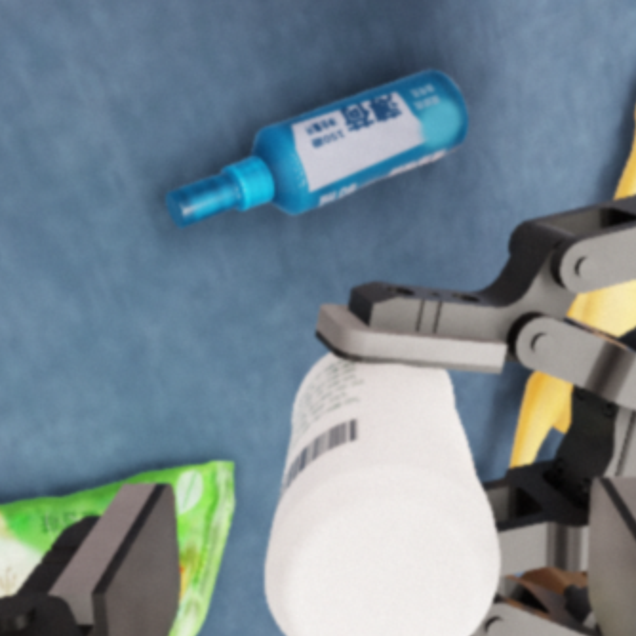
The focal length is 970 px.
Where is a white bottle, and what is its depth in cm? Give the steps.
Location: (404, 583)
Opposite edges: (276, 505), (496, 538)
Apparent span = √((496 − 276)² + (538 − 505)²) = 222 px
True span ≈ 3.5 cm
Distance = focal length × true span ÷ apparent span = 970 × 3.5 ÷ 222 = 15.3 cm
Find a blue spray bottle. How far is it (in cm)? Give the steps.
Location: (421, 130)
Opposite edges: (347, 97), (377, 180)
Apparent span = √((377 − 347)² + (180 − 97)²) = 88 px
True span ≈ 4.3 cm
Distance = focal length × true span ÷ apparent span = 970 × 4.3 ÷ 88 = 47.4 cm
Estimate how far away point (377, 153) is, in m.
0.476
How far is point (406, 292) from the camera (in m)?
0.213
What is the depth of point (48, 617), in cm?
10.5
